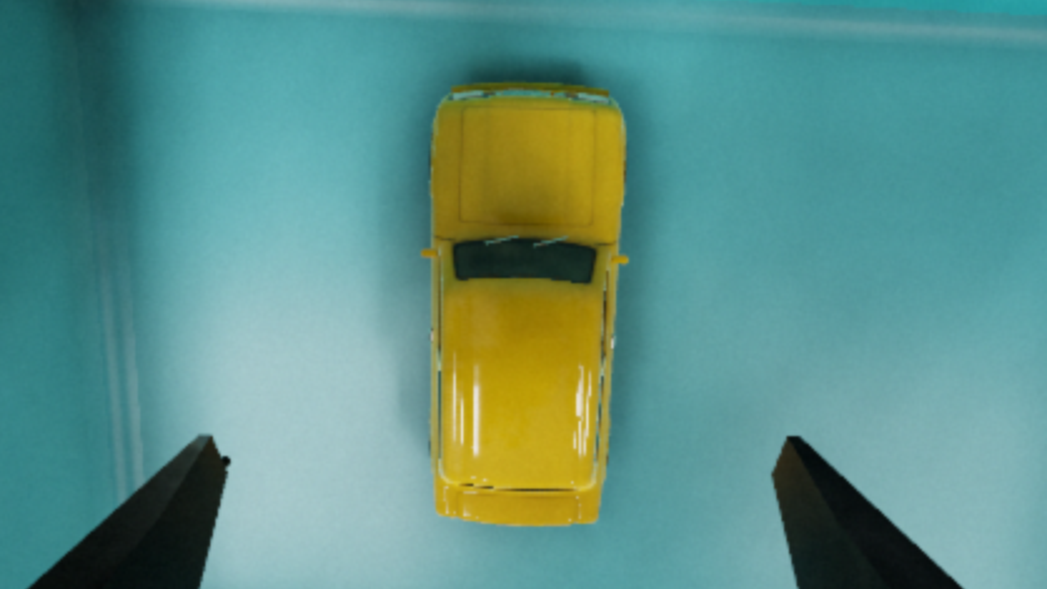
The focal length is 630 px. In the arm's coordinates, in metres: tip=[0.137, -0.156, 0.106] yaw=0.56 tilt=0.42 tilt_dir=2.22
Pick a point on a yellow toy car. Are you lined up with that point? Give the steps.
Yellow toy car: pixel (519, 294)
Spot straight below the gripper: (508, 373)
Offset right in the image ≈ 0.003 m
Offset up in the image ≈ 0.017 m
Image right, in the arm's axes = (cos(yaw), sin(yaw)) = (cos(0.56), sin(0.56)) = (0.847, 0.531)
Image up, in the arm's axes = (-sin(yaw), cos(yaw)) = (-0.531, 0.847)
Move = offset right × image right + offset up × image up = 0.003 × (0.847, 0.531) + 0.017 × (-0.531, 0.847) = (-0.006, 0.016) m
New position = tip + move = (0.137, -0.156) + (-0.006, 0.016) = (0.131, -0.140) m
Distance to move = √((-0.006)² + 0.016²) = 0.017 m
Lined up (within 0.02 m)? 0.017 < 0.02, so yes
